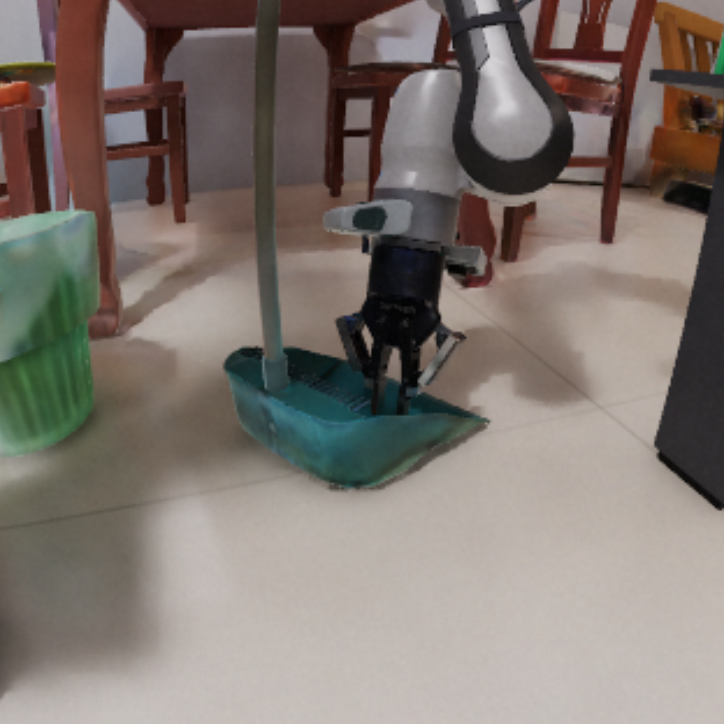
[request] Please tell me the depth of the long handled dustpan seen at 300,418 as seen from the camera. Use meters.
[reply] 0.490
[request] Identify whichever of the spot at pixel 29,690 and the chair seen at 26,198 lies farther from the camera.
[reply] chair seen at 26,198
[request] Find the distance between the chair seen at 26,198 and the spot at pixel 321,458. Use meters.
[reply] 0.700
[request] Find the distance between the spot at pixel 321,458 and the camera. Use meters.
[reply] 0.504
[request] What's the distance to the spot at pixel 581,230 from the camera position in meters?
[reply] 1.531
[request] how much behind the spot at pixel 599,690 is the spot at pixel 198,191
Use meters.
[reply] 1.869
